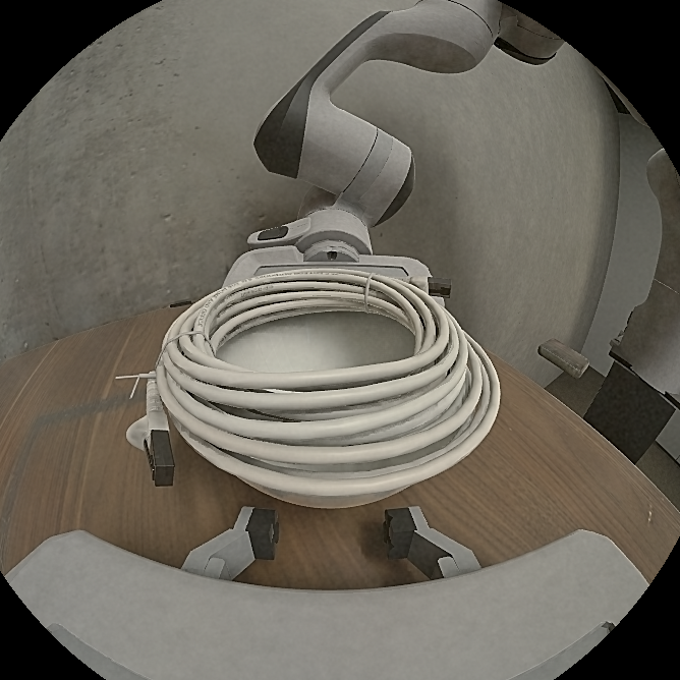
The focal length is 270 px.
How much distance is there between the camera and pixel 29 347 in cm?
24.8

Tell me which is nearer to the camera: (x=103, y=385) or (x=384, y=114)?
(x=103, y=385)

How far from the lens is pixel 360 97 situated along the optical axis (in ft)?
1.124

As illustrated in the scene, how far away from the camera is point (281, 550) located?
101mm

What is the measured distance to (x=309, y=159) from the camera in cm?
22.4

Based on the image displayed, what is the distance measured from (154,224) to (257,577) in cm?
42.8

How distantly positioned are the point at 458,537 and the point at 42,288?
586 mm

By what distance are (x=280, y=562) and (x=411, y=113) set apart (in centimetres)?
64.7

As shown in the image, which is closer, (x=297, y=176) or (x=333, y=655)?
(x=333, y=655)

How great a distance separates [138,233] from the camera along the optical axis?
30.1 cm

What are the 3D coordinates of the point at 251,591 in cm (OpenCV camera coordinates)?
(-2.2, 6.5, 4.6)

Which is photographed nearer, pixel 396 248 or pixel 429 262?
pixel 396 248

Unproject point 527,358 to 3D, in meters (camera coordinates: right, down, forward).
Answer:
(0.925, 0.078, 1.113)

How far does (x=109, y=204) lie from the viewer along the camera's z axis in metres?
0.257

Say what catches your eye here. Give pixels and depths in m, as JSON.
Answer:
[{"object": "white ethernet cable", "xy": [235, 429], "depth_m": 0.065}]

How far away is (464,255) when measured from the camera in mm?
610

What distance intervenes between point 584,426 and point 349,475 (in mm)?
240

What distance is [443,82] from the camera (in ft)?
1.225
